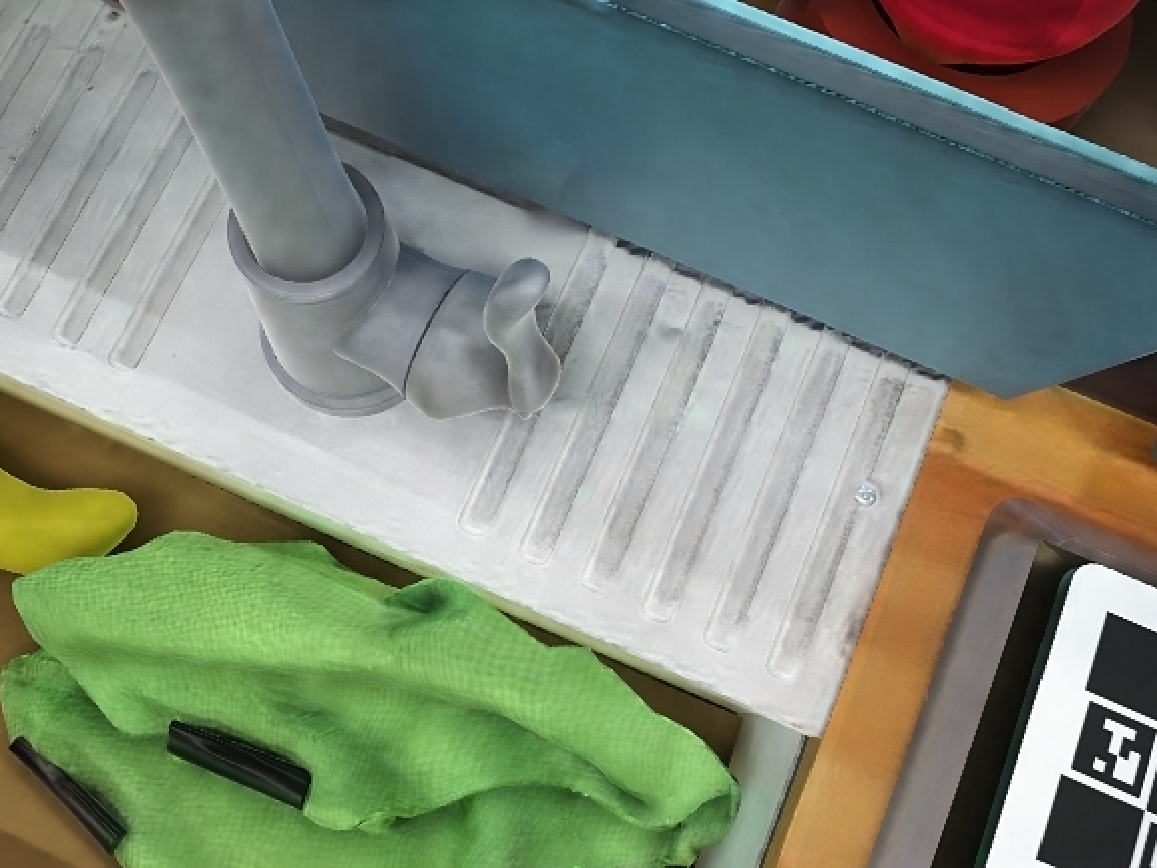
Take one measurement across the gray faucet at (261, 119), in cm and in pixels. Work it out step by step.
Real size ≈ 2.1 cm
Edge pixels: (203, 150), (311, 93)
Size in pixels = √((311 − 203)² + (150 − 93)²) = 122 px
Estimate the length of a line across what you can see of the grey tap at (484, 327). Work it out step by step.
Real size ≈ 3.2 cm
Edge pixels: (484, 273), (484, 409)
Size in pixels = 409 − 273 = 136 px
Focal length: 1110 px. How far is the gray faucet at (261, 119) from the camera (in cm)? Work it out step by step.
Depth = focal length × real size ÷ size in pixels = 1110 × 2.1 ÷ 122 = 19.1 cm
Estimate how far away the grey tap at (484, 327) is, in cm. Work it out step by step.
Depth = focal length × real size ÷ size in pixels = 1110 × 3.2 ÷ 136 = 26.1 cm
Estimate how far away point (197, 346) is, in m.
0.314
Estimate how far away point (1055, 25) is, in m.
0.173
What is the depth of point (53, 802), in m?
0.364
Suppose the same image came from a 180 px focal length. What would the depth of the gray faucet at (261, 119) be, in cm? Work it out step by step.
Depth = focal length × real size ÷ size in pixels = 180 × 2.1 ÷ 122 = 3.1 cm
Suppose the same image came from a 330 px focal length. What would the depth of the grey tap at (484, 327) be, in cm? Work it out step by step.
Depth = focal length × real size ÷ size in pixels = 330 × 3.2 ÷ 136 = 7.8 cm
